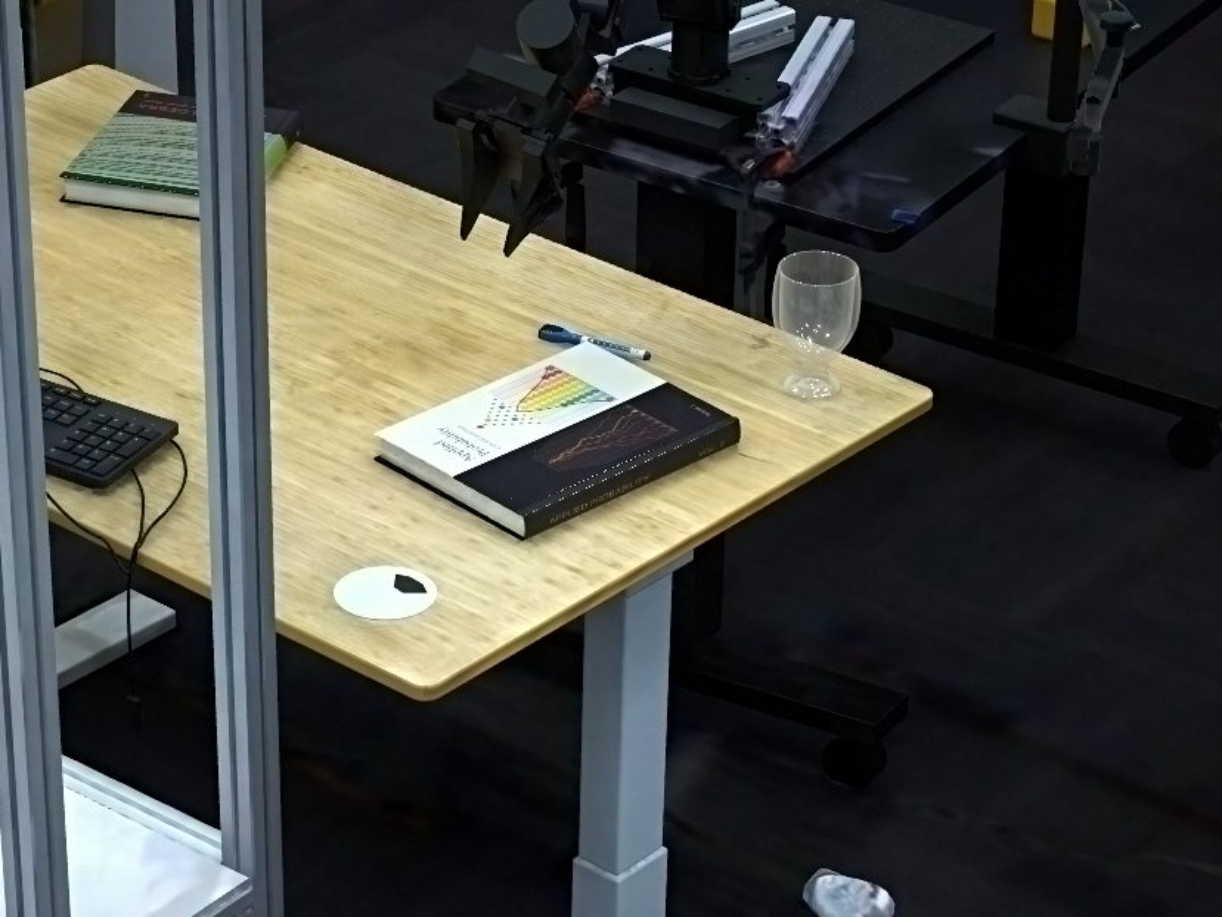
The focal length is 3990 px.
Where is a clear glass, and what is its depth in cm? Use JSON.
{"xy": [818, 328], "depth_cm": 388.2}
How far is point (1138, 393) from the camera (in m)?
5.249
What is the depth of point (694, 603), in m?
4.655
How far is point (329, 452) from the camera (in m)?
3.847
